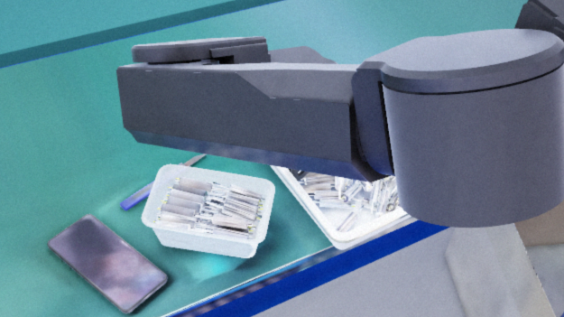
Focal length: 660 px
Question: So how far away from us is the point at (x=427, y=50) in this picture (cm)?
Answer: 45.8 cm.

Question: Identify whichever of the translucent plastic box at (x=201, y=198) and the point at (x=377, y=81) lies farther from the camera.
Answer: The translucent plastic box at (x=201, y=198).

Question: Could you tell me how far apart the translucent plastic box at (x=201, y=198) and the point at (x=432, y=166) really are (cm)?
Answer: 62.0 cm.

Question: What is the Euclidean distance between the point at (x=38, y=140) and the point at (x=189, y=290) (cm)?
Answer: 39.8 cm.

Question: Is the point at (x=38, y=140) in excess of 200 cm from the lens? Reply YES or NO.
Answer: NO.

